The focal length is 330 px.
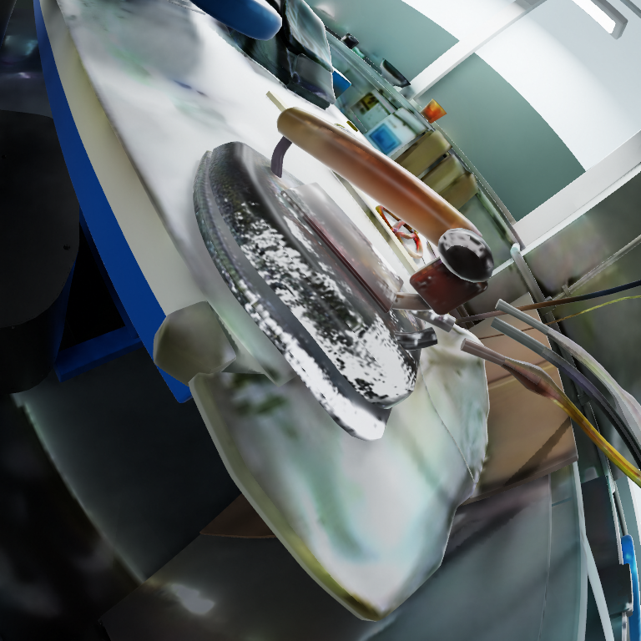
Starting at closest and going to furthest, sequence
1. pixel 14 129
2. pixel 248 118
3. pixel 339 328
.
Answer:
pixel 339 328 → pixel 248 118 → pixel 14 129

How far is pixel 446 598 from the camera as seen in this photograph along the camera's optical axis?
179 millimetres

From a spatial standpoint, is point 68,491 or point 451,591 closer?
point 451,591

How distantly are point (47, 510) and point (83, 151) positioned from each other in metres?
0.75

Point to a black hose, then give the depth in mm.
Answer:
[630,442], 134 mm

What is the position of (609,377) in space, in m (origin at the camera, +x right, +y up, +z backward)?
(0.200, -0.040, -0.166)

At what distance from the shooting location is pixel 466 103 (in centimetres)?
95.9

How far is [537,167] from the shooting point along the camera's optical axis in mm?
886

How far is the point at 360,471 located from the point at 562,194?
3.704ft

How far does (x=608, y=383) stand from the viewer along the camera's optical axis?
16.6 centimetres

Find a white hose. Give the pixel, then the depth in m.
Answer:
(627, 407), 0.157 m

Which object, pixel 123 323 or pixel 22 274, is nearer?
pixel 22 274

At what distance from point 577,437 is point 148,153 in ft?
3.73

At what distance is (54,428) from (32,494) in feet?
0.58

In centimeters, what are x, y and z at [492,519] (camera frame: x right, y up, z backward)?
(15.3, -17.8, -23.3)

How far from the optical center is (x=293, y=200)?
200 millimetres

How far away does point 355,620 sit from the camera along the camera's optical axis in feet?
0.67

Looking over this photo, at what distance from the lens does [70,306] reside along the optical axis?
0.71 meters

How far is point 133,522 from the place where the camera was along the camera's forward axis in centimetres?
61.3
